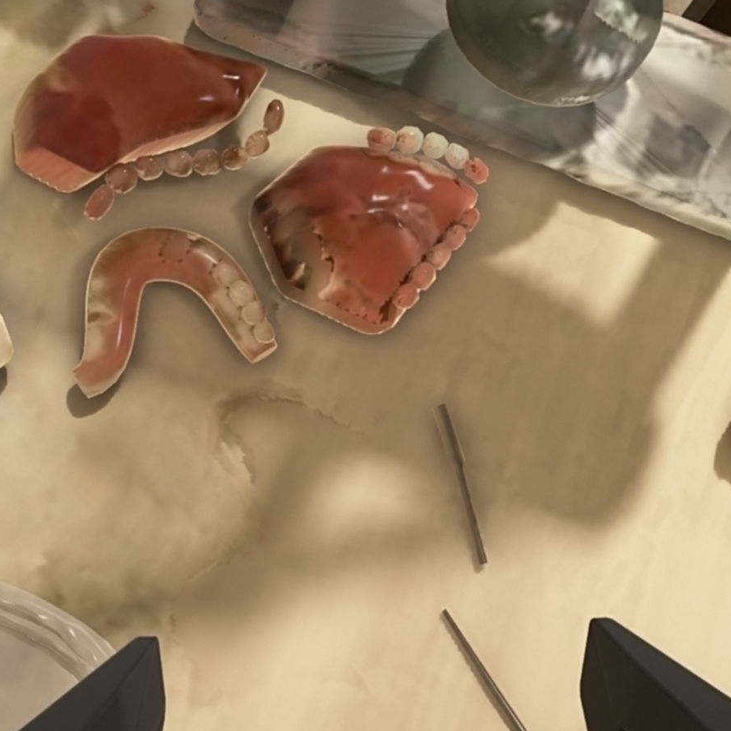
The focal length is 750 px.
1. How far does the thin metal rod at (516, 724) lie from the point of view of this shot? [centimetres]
19.5 cm
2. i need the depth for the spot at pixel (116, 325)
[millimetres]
198 mm
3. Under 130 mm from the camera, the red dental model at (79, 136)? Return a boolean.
false
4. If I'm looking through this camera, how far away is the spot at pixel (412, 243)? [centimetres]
20.5 cm
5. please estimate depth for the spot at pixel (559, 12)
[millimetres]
190 mm
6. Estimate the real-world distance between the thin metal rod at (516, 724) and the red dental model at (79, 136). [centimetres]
19.1 cm
